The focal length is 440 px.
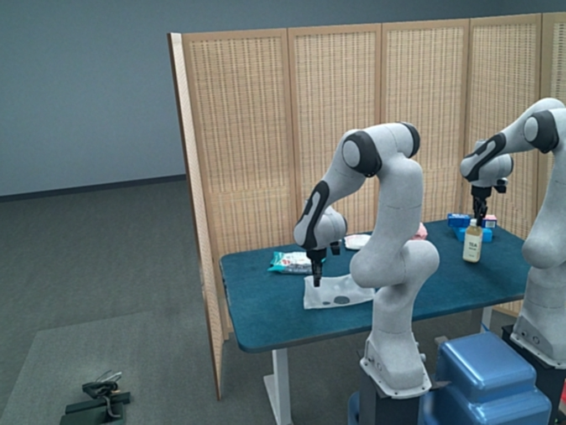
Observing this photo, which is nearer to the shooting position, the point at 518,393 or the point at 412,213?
the point at 412,213

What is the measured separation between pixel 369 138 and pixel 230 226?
1443 mm

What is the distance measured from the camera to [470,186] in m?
2.531

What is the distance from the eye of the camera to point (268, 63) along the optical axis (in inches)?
84.82

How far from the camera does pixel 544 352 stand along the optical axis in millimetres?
1325

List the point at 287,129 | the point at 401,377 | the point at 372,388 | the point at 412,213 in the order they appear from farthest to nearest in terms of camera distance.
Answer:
the point at 287,129 → the point at 372,388 → the point at 401,377 → the point at 412,213

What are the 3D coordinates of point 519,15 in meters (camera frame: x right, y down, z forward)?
(0.974, -0.810, 1.824)

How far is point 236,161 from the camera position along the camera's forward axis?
2.294m

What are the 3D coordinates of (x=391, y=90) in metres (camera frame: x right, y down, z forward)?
(0.569, -0.642, 2.330)

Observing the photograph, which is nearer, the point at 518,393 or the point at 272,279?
the point at 518,393

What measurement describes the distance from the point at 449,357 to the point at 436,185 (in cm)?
142.4

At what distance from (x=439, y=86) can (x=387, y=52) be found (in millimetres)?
349

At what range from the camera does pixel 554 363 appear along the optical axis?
1.290 meters

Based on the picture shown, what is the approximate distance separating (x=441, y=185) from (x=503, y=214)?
369 mm

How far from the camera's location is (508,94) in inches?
80.95

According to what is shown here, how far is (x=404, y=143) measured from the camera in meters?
1.120

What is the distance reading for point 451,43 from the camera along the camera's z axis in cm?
228.7

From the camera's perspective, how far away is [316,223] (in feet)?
4.427

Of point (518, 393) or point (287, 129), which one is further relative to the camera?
point (287, 129)

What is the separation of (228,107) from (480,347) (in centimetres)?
153.2

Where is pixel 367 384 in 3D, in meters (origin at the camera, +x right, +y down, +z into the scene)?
(0.262, 0.533, 1.373)

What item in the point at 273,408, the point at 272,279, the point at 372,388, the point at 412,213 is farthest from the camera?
the point at 273,408

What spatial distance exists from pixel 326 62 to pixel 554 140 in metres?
1.273
